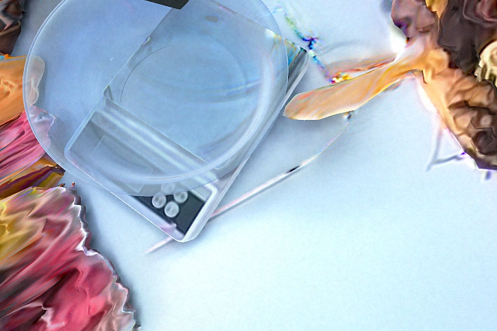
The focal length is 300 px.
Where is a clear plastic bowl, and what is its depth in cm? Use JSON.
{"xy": [159, 110], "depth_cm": 27.8}
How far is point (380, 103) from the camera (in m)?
0.32
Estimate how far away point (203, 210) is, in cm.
26.2
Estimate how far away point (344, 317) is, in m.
0.26
